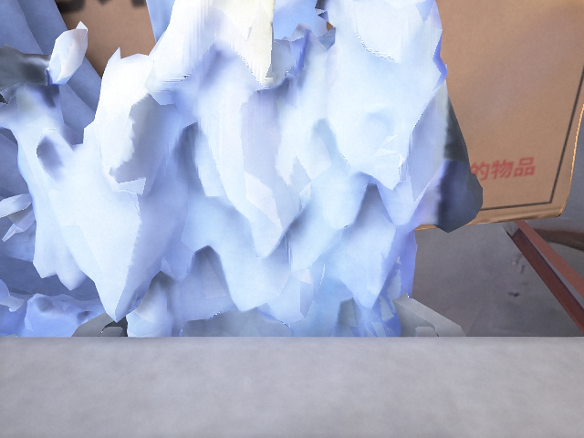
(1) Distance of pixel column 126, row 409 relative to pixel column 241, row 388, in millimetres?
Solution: 25
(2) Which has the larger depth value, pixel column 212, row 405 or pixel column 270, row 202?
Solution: pixel column 270, row 202
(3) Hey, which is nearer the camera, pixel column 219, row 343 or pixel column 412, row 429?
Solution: pixel column 412, row 429
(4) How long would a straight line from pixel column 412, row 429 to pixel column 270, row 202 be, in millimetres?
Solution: 62
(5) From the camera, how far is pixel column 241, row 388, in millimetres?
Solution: 103
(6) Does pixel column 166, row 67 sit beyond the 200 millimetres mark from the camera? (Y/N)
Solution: N.
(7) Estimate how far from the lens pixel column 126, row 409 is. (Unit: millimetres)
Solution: 98
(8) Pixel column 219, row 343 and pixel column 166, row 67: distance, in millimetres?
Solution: 69
